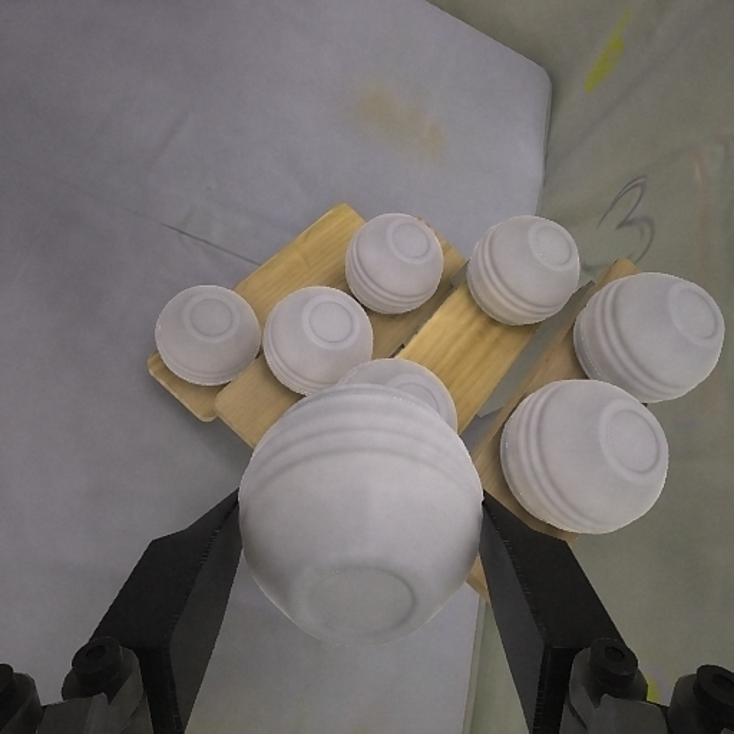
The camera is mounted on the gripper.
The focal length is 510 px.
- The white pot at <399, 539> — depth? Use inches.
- approx. 3.9 in
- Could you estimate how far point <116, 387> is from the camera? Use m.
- approx. 0.348 m
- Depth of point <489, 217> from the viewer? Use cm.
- approx. 52.4 cm
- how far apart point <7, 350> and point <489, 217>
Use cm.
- approx. 43.5 cm
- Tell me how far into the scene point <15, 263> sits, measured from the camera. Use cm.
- approx. 35.3 cm
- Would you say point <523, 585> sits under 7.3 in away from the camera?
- yes
